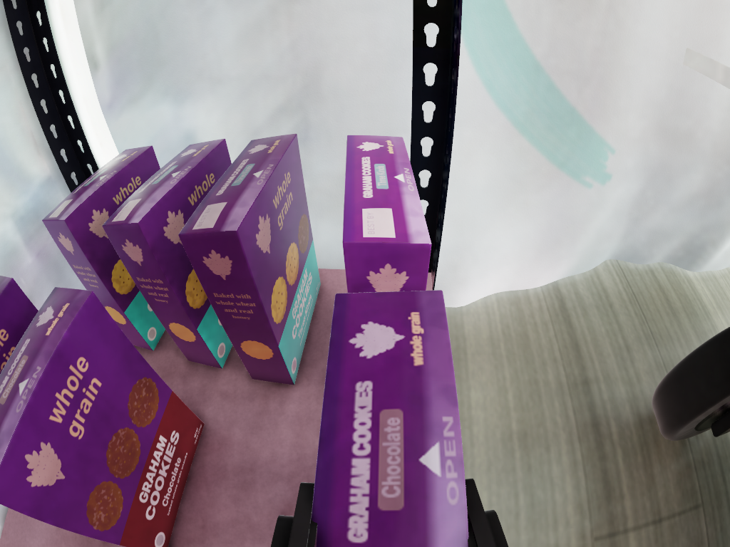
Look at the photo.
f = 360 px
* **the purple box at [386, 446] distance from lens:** 10.1 cm.
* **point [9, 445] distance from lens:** 9.8 cm.
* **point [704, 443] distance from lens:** 30.0 cm.
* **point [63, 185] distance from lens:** 34.7 cm.
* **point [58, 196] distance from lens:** 33.8 cm.
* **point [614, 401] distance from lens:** 37.5 cm.
